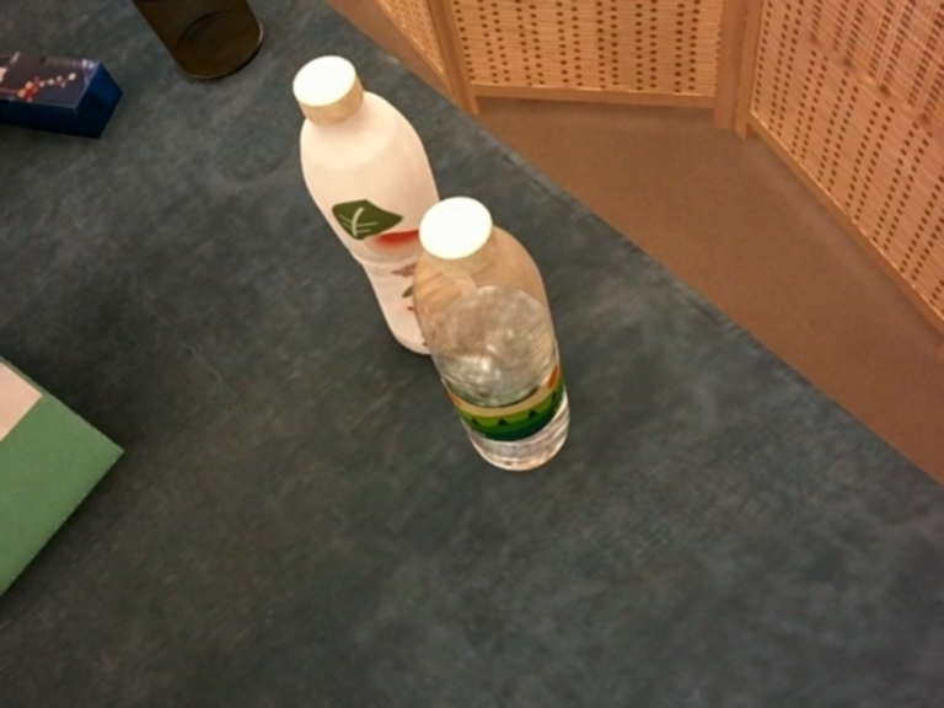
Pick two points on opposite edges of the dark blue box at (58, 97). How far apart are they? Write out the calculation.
True span ≈ 6.3 cm
Edge pixels: (55, 132), (62, 57)
Span in pixels = sqrt((62 - 55)^2 + (132 - 57)^2) = 75 px
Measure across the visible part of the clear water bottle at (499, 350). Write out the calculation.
True span ≈ 6.0 cm
Edge pixels: (439, 372), (554, 332)
Span in pixels = sqrt((554 - 439)^2 + (372 - 332)^2) = 122 px
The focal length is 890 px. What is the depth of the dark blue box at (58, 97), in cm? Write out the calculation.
Distance = focal length * true span / span in pixels = 890 * 6.3 / 75 = 74.8 cm
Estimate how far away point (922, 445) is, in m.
1.257
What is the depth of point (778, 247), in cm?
143.7
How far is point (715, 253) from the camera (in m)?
1.452
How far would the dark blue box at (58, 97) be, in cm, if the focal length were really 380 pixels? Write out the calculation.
Distance = focal length * true span / span in pixels = 380 * 6.3 / 75 = 31.9 cm
